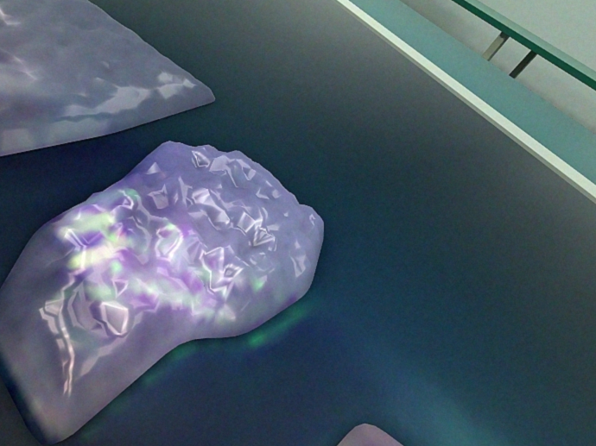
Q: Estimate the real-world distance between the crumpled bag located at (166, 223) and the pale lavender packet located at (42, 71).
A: Approximately 9.4 centimetres.
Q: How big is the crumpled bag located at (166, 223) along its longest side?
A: That's around 11.3 centimetres.
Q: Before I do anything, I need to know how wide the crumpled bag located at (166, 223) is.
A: It measures about 5.8 centimetres.
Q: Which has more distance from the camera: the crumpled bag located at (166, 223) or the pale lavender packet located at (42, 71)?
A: The pale lavender packet.
